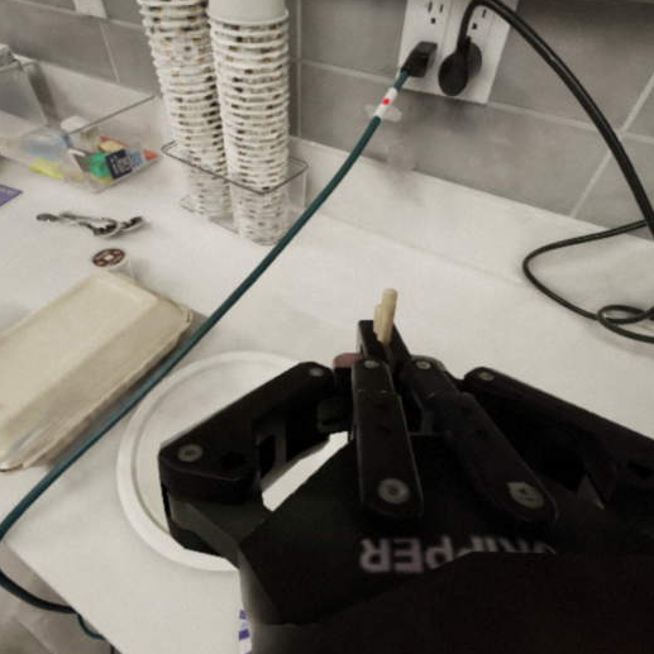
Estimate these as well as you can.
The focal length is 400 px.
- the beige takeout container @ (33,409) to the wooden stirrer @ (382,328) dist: 34 cm.
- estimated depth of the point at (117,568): 32 cm.
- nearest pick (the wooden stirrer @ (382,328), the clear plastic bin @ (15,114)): The wooden stirrer.
